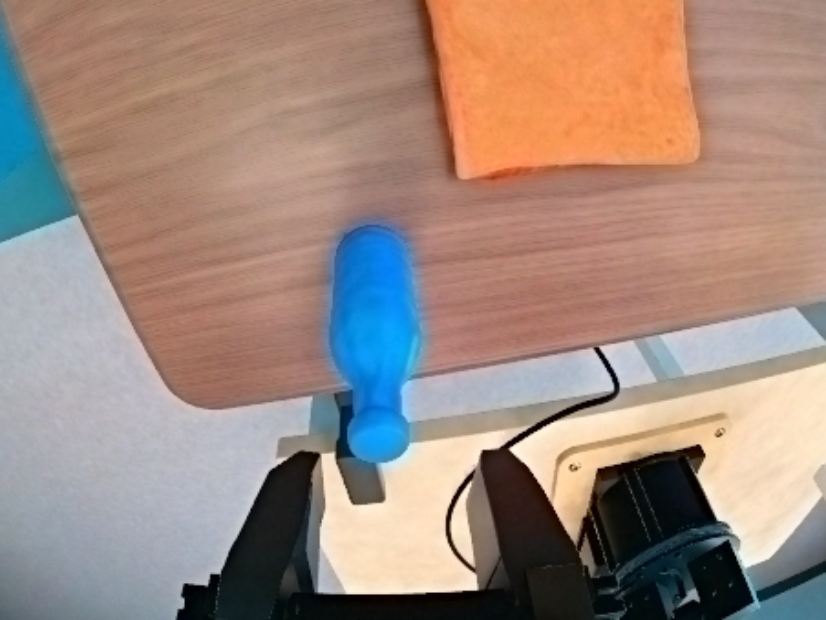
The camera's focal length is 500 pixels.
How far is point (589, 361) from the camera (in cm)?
119.7
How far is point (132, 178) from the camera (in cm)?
19.3
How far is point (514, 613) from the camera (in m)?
0.095
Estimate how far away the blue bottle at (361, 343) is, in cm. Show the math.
True span ≈ 3.0 cm
Edges: (329, 343), (421, 343)
Span in the image = 421 - 329 = 92 px
Depth = focal length * true span / span in the image = 500 * 3.0 / 92 = 16.3 cm
